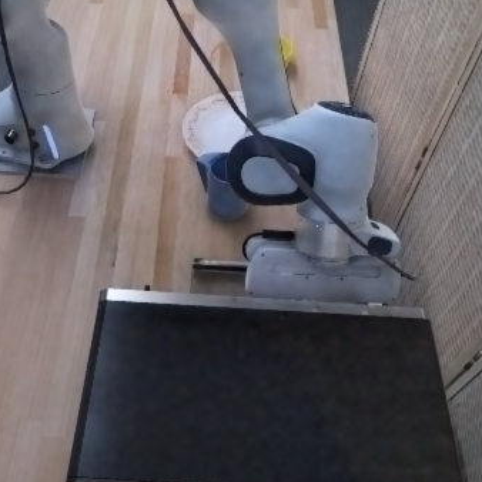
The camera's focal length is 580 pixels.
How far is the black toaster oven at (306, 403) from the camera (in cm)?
64.5
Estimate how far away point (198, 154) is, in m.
1.154
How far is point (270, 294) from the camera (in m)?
0.763
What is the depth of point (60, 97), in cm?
104.1
